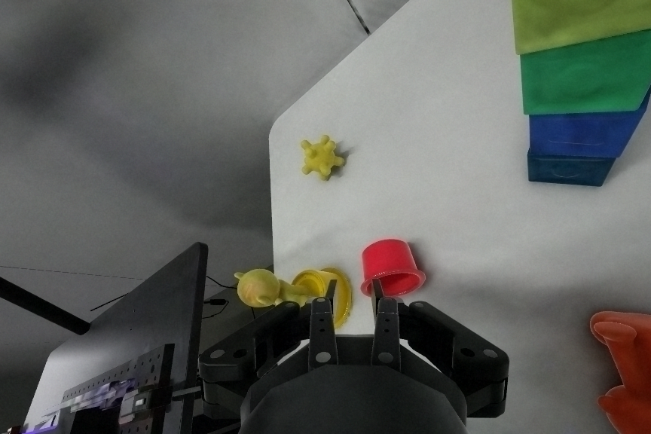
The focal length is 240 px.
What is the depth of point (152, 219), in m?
0.853
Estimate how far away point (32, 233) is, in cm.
79.2
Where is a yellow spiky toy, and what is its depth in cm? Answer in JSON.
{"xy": [319, 162], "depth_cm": 38.6}
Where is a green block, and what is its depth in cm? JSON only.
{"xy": [601, 66], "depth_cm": 12.1}
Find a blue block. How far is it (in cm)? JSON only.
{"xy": [584, 134], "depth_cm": 16.5}
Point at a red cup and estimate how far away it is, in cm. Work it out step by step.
Position in the image: (377, 258)
Edges: (363, 268), (416, 267)
Span in pixels = √((416 - 363)² + (268 - 267)²) = 53 px
True span ≈ 5.6 cm
Distance = focal length · true span / span in pixels = 240 · 5.6 / 53 = 25.4 cm
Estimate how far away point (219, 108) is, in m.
0.561
